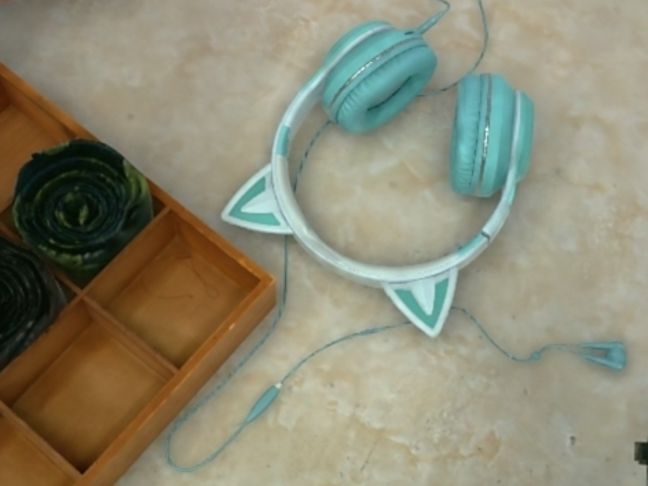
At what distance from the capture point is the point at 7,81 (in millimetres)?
761

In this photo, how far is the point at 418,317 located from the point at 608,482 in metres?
0.167

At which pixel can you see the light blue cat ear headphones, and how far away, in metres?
(395, 72), 0.741 metres

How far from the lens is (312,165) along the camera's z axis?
2.608 feet

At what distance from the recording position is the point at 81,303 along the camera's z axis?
696 millimetres

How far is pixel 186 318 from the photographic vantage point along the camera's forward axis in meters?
0.735

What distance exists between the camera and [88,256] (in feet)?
2.257

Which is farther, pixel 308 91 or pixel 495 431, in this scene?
pixel 308 91

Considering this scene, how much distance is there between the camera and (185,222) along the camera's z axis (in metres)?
0.721

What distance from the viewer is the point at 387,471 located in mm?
702

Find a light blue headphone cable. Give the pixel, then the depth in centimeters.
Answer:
(275, 388), 71.8 centimeters

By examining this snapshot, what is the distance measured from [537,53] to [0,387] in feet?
1.575

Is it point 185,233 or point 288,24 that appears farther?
point 288,24

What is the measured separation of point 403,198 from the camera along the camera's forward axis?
0.786m

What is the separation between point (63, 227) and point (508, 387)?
0.319 metres

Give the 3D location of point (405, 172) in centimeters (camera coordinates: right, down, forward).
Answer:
(6.1, -5.3, 79.6)

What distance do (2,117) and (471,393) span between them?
0.400m

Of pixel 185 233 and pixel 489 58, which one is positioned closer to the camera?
pixel 185 233

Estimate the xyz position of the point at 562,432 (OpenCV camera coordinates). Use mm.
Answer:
(162, 129, 718)
